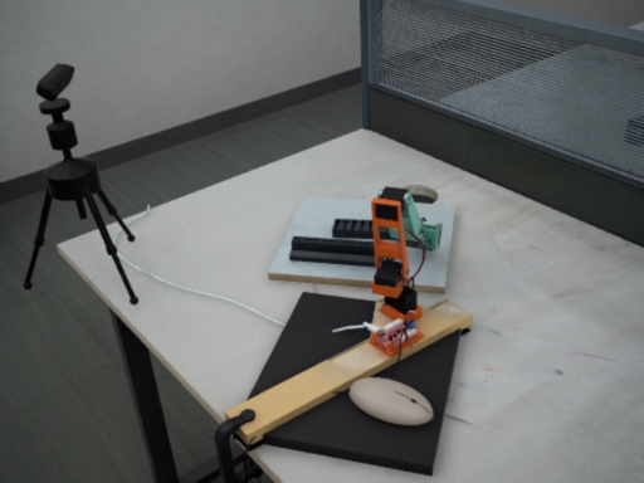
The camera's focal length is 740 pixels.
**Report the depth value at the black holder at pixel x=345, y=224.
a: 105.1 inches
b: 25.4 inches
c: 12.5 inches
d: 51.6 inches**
d

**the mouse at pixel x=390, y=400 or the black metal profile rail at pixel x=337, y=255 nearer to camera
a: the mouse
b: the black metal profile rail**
a

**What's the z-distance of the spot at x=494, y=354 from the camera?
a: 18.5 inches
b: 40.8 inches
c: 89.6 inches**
b

